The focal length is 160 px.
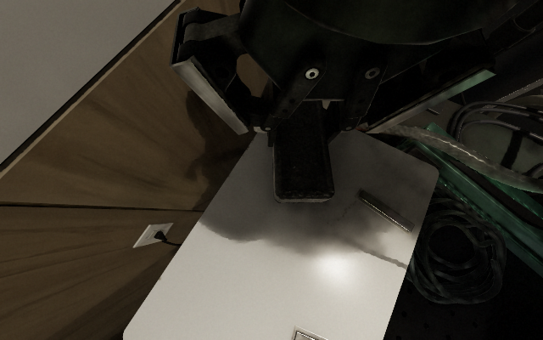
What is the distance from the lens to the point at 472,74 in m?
0.071

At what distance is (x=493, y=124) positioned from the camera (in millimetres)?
265

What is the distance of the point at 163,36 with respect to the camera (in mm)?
313

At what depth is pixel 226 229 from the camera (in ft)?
0.555

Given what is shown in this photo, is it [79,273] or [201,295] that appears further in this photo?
[79,273]

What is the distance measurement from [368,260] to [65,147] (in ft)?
1.499

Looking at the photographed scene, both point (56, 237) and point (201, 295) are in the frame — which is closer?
point (201, 295)

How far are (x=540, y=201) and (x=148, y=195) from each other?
0.798 m

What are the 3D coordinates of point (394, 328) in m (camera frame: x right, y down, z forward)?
(0.138, 0.178, 0.184)

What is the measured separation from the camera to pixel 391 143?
0.833ft

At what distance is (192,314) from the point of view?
15.0 centimetres

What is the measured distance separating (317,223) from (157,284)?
0.167m

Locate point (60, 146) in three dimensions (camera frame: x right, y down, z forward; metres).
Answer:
(-0.333, -0.037, 0.259)

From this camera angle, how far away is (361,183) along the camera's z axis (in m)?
0.178

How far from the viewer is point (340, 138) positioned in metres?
0.193

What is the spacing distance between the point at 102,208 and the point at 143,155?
0.496 feet

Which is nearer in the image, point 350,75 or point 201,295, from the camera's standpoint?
point 350,75

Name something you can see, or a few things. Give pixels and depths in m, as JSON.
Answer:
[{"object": "dark grey cable coil", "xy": [456, 134], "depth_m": 0.246}]
